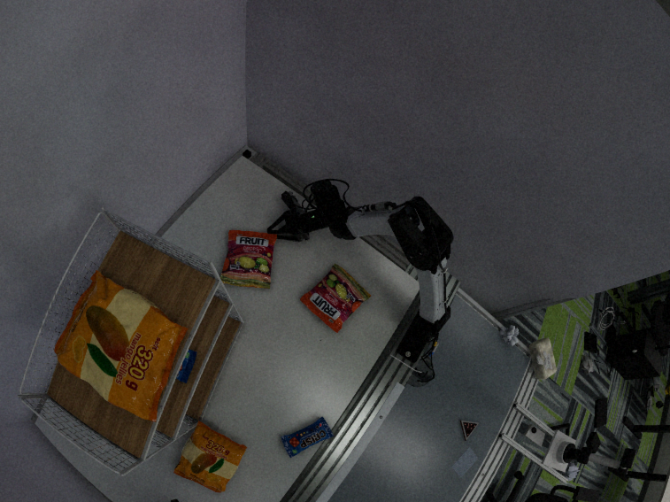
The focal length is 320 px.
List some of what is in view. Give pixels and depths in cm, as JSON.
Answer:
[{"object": "blue candy bag", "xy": [320, 428], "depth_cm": 73.1}, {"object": "orange candy bag", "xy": [128, 376], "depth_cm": 30.2}, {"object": "white wire shelf", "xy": [175, 373], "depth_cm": 37.6}]

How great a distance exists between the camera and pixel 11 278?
1.257ft

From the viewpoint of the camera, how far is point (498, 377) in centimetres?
89.3

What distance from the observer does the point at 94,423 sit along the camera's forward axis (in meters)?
0.311

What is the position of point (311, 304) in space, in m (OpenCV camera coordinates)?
(-0.065, 0.144, 0.847)

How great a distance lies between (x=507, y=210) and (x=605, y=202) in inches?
9.12

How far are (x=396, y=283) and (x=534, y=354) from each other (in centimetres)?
58.7

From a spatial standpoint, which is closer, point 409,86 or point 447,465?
point 409,86

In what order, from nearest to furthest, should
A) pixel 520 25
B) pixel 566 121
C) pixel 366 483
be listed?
pixel 520 25
pixel 566 121
pixel 366 483

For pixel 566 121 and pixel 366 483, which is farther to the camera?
pixel 366 483

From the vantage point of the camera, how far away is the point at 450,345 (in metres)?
0.894

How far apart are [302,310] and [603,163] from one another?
0.791 metres

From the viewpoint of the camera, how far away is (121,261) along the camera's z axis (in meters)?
0.404

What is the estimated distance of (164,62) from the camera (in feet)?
1.573

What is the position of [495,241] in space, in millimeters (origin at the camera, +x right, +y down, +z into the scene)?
(410, -32, 741)

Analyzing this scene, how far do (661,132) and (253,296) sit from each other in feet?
3.196

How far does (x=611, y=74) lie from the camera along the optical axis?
288 millimetres

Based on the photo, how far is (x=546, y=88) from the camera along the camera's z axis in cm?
38.3
